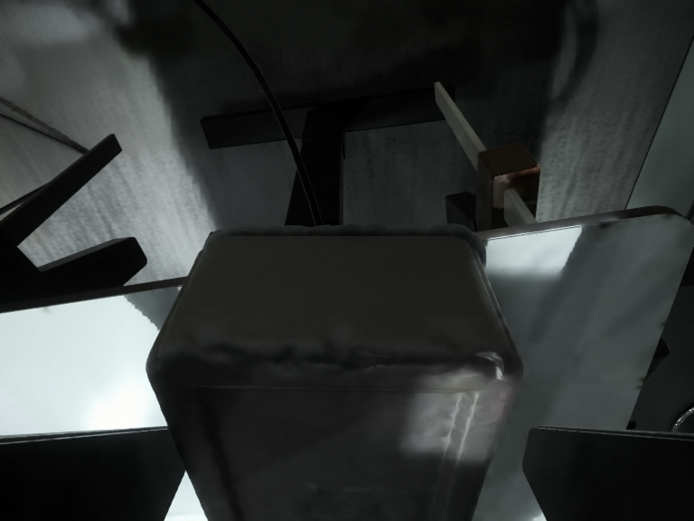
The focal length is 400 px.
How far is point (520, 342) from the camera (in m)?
0.088
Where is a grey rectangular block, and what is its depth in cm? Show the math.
Pixel: (252, 380)
Edges: (145, 371), (523, 371)
Size in the image = 523 - 145 = 378 px
Actual size ≈ 4.7 cm
Depth = focal length × actual size / size in the image = 400 × 4.7 / 378 = 5.0 cm
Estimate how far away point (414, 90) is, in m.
0.888
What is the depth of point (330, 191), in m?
0.594
